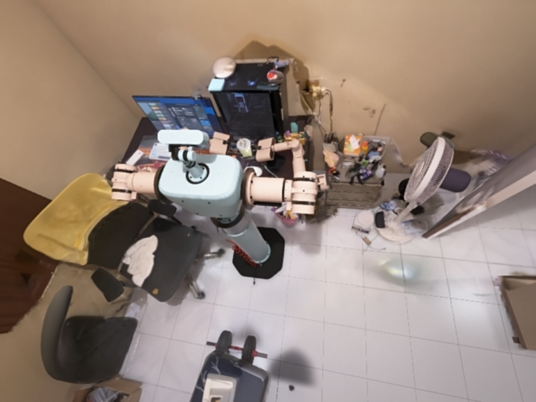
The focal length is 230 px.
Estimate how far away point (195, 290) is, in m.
1.873
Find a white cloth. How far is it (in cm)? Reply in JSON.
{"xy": [141, 251], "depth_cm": 163.8}
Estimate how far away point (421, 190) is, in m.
1.171
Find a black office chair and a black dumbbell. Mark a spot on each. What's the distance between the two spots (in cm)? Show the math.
Black office chair: pixel (108, 251), depth ~ 149.0 cm
Black dumbbell: pixel (227, 341), depth ~ 162.6 cm
Difference in the image plane ~ 101.6 cm
Depth difference = 162.6 - 149.0 = 13.6 cm
Distance = sqrt(difference in the image plane**2 + depth difference**2) = sqrt(101.6**2 + 13.6**2) = 102.5 cm
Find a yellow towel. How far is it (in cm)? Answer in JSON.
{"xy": [56, 227], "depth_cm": 118.7}
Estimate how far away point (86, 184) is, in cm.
124.7
